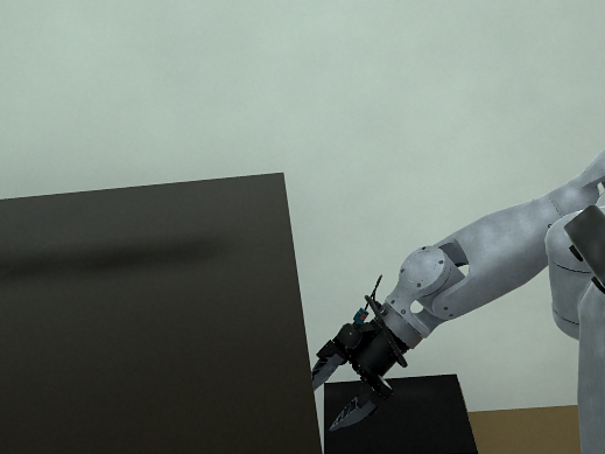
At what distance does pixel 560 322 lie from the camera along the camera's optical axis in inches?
33.91

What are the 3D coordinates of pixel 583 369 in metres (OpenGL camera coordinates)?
(0.260, -0.132, -0.741)

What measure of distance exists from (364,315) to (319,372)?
136 mm

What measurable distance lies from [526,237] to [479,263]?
7.1 cm

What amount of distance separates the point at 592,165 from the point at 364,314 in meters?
0.37

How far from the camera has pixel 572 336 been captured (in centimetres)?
85.0

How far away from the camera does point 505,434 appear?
155.8cm

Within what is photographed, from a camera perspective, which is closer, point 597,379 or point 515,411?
point 597,379

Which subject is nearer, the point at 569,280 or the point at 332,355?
the point at 569,280

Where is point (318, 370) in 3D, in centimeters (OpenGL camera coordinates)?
(2.5, -21.8, -119.9)

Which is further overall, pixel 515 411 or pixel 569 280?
pixel 515 411

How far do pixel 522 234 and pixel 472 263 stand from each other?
0.254 ft

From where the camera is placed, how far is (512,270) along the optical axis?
1093 millimetres

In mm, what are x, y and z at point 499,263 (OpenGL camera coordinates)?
(268, -49, -1087)

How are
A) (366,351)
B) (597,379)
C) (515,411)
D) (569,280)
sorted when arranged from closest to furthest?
(597,379) < (569,280) < (366,351) < (515,411)

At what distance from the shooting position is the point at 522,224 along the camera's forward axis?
1095mm

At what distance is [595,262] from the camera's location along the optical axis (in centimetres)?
60.5

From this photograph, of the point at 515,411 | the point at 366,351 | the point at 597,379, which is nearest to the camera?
the point at 597,379

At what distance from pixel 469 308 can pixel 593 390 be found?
41.5 cm

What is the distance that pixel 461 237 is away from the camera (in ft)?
3.76

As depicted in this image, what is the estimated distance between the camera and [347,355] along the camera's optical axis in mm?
1165

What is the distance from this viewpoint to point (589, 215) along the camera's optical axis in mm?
658

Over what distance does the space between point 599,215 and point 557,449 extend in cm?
98.7
